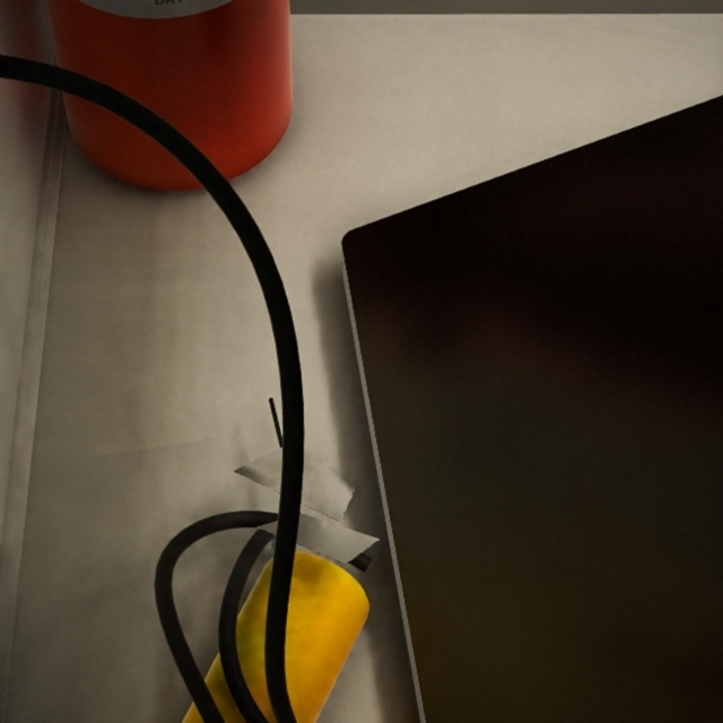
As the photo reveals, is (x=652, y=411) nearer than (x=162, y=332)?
Yes

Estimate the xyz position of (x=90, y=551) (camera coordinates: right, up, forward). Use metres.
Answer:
(-0.087, -0.061, 0.598)

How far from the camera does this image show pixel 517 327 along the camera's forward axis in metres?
0.597

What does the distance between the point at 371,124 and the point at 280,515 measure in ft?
0.894

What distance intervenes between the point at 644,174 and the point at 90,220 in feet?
0.663

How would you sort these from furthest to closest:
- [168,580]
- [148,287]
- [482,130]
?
[482,130], [148,287], [168,580]

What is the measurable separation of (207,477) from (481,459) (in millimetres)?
96

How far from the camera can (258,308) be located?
0.653m

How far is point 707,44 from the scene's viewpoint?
725 mm

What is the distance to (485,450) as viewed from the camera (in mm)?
580

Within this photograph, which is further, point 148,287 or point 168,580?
point 148,287

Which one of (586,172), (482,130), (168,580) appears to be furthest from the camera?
(482,130)

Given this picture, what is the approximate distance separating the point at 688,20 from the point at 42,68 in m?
0.374

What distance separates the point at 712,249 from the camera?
0.584 meters

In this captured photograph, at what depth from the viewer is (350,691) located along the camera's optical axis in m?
0.572

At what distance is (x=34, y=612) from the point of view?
58.6 centimetres

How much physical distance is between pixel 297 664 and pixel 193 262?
0.180 meters

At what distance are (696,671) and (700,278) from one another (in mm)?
129

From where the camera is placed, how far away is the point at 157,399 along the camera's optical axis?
2.071 ft

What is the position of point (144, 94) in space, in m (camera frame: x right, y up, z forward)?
(-0.075, 0.092, 0.637)

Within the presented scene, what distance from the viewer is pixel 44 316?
0.650 metres

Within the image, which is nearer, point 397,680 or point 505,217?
point 397,680

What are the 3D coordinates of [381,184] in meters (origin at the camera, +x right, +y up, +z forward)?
(0.007, 0.065, 0.685)
